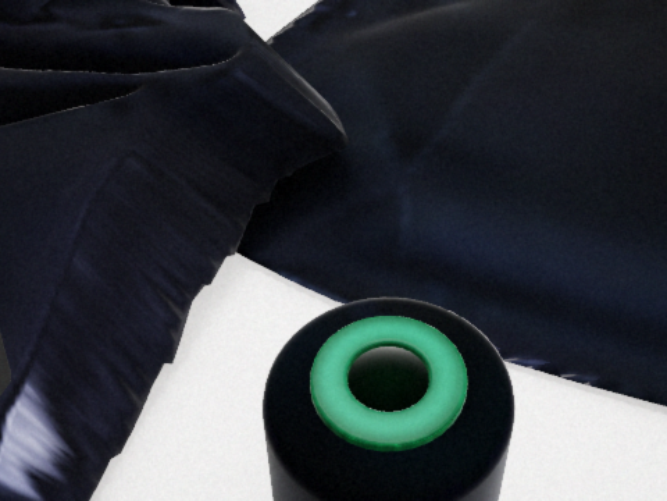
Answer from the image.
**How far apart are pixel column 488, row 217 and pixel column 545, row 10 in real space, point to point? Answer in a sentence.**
Measured point to point, pixel column 488, row 217 and pixel column 545, row 10 are 7.7 in apart.

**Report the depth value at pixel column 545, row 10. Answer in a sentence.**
From the lens, pixel column 545, row 10 is about 17.3 in away.

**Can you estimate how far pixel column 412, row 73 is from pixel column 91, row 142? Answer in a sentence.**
A straight line from pixel column 91, row 142 to pixel column 412, row 73 would be 7.3 in long.

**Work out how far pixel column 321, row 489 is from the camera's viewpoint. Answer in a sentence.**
The depth at pixel column 321, row 489 is 5.0 in.

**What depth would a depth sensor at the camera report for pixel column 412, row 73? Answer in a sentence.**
From the lens, pixel column 412, row 73 is about 15.4 in away.

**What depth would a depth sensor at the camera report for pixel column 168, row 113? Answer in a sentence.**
The estimated depth of pixel column 168, row 113 from the camera is 11.1 in.

